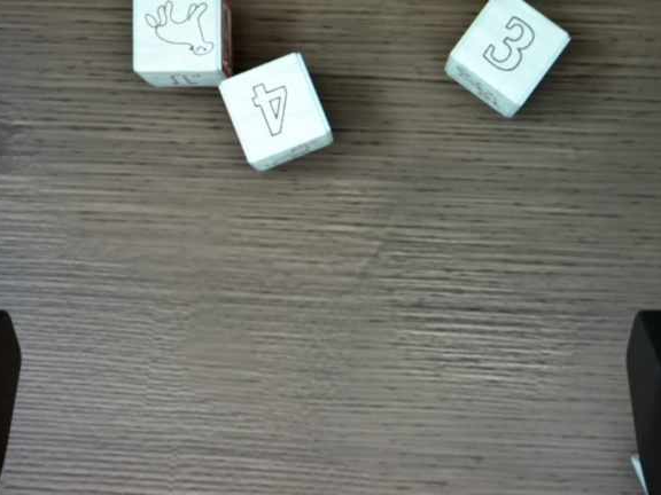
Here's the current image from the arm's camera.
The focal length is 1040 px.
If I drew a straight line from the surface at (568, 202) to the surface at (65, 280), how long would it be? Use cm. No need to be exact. 18
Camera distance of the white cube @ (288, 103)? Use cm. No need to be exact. 35
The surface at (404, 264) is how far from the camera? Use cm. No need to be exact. 38
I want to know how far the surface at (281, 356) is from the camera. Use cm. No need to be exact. 38
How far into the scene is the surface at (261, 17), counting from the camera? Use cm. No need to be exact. 38
